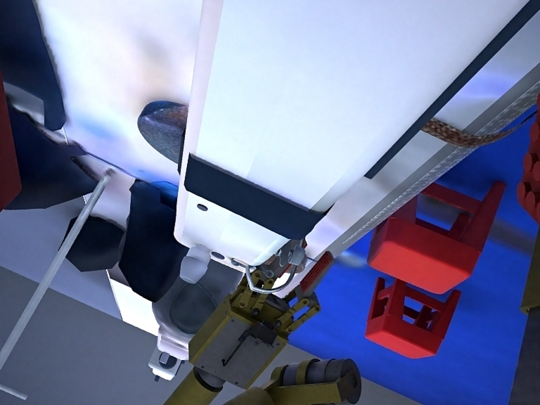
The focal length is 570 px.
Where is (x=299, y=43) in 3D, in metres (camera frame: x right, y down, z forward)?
(0.011, -0.058, 0.208)

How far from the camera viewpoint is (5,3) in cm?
67.0

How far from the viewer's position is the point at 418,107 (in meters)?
0.215

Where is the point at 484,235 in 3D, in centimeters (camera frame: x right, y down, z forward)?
(70.8, 11.0, 188.6)

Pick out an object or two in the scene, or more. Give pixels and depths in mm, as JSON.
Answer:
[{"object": "red stool", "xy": [405, 259], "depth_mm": 1941}, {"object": "brown woven strap", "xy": [472, 142], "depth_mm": 591}]

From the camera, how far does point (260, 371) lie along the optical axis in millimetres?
743

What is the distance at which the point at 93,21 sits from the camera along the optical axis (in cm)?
66.4

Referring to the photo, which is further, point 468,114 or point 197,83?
point 468,114

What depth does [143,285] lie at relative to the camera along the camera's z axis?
100.0cm

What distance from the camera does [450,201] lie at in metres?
1.929

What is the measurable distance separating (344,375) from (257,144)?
0.732 metres

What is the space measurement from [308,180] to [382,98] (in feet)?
0.301

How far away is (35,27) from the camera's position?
2.331 feet

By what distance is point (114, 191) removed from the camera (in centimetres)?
120.2

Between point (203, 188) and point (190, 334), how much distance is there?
2.866ft

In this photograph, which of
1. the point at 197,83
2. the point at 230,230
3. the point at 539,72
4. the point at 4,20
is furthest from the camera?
the point at 4,20

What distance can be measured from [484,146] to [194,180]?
164.5 centimetres
